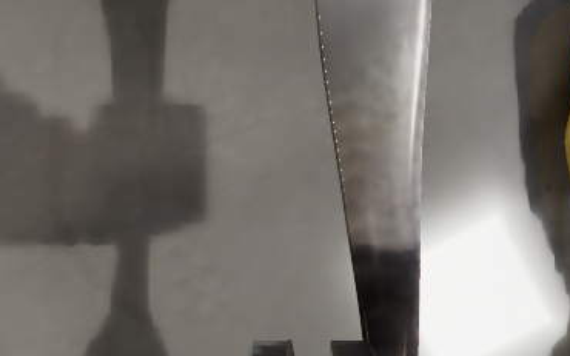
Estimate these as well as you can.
distance from camera to point (358, 63), in metres? Answer: about 0.186 metres
distance from camera to point (401, 63), in metres? Answer: about 0.186 metres
distance from camera to point (367, 14), in metres? Answer: about 0.185 metres
distance from camera to point (390, 162), in metres? Answer: about 0.187 metres
distance from camera to point (368, 293), in metres? Answer: about 0.187 metres
